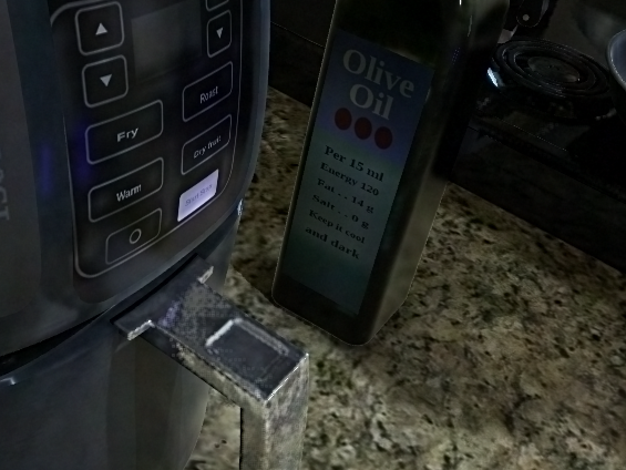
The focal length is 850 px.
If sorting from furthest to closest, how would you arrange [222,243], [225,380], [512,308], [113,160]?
[512,308] > [222,243] > [225,380] > [113,160]

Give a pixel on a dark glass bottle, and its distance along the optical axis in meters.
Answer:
(382, 50), 0.427 meters

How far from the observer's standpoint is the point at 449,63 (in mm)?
416

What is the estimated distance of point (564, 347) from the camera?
575 millimetres

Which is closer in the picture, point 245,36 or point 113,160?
point 113,160

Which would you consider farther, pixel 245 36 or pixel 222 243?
pixel 222 243

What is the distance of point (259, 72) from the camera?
30.9 centimetres

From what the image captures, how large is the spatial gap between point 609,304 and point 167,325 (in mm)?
428

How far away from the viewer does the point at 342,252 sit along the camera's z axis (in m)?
0.50

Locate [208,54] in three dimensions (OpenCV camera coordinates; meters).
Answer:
(-0.032, -0.056, 0.265)

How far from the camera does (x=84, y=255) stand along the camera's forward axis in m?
0.25

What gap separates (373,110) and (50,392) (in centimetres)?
23.9

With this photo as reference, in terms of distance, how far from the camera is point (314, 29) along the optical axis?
0.74 m

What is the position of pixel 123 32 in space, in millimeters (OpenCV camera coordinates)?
(-51, -54, 228)

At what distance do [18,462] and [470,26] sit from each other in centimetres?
27.8

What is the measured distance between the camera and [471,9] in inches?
16.06

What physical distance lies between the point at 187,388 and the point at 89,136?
173 millimetres

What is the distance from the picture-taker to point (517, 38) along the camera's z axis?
0.83 meters
